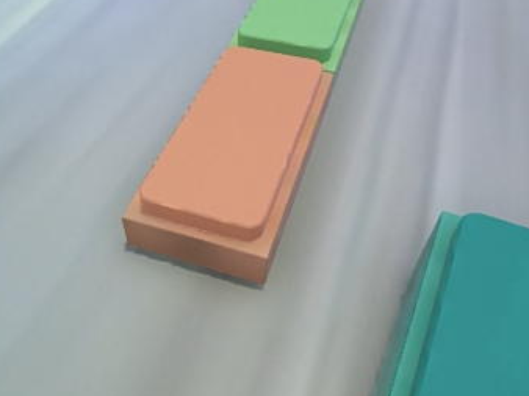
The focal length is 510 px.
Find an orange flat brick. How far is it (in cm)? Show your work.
Pixel: (273, 122)
Edges: (172, 134), (301, 180)
Span in pixels = √((301 - 172)² + (180 - 134)²) = 137 px
True span ≈ 3.1 cm
Distance = focal length · true span / span in pixels = 510 · 3.1 / 137 = 11.5 cm
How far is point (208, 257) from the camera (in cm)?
10.4
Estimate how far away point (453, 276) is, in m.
0.076
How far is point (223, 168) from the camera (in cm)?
10.6
